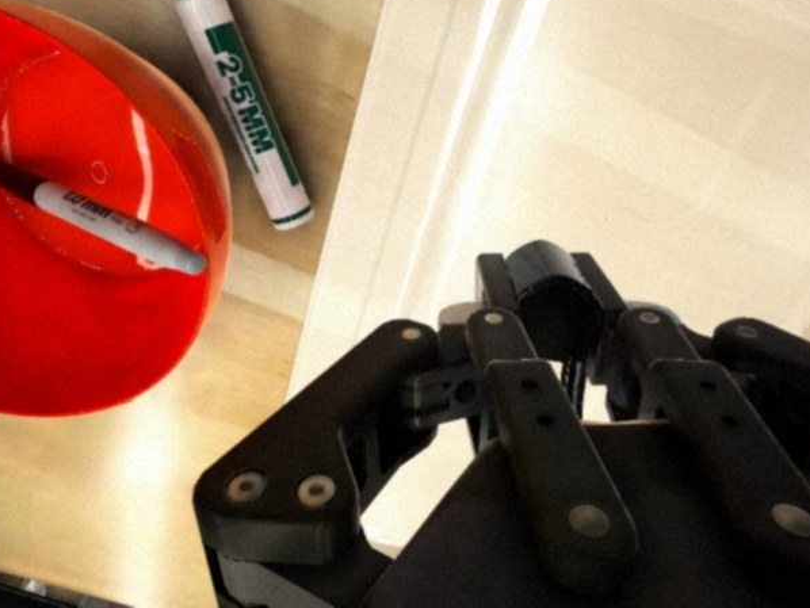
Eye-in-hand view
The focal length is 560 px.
estimated depth of the green capped marker at <253, 144>: 220 mm
offset from gripper axis to the grey marker at <121, 222>: Left: 129 mm, then up: 11 mm
the green capped marker at <253, 144> height off gripper centerline, wrist view: Up: 25 mm
gripper lateral delta to the green capped marker at <253, 144>: Left: 97 mm
the grey marker at <121, 222> approach depth from fingertips: 21 mm
